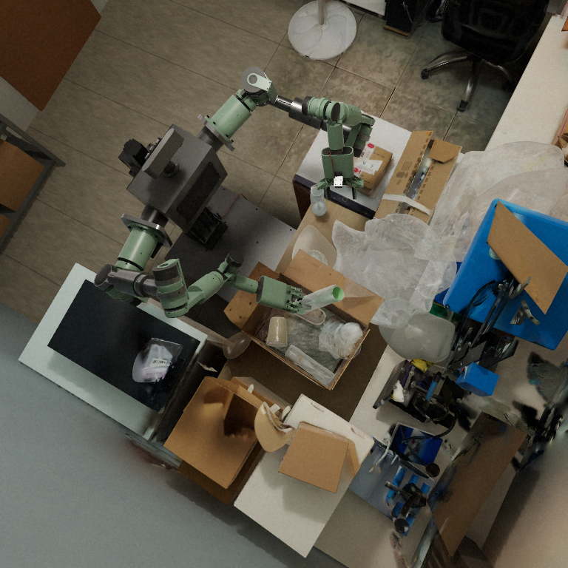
> Work out how far the black office chair at (x=501, y=26) is from the camera's viewpoint. (Unit: metres)
2.36
> Relative to the brown carton at (x=223, y=449), how far back does the black machine at (x=108, y=328) sit? (Unit: metres)
0.42
> In terms of distance to the camera, which is greater: point (x=314, y=452) or point (x=159, y=344)?
point (x=159, y=344)
> Where along the depth axis is point (x=266, y=521), counting from the camera? (Unit: metres)
1.50
> Please report the distance between the lens and point (x=338, y=316). (Unit: metres)
1.98
> Please report the distance between the lens and point (x=244, y=129). (Unit: metres)
3.13
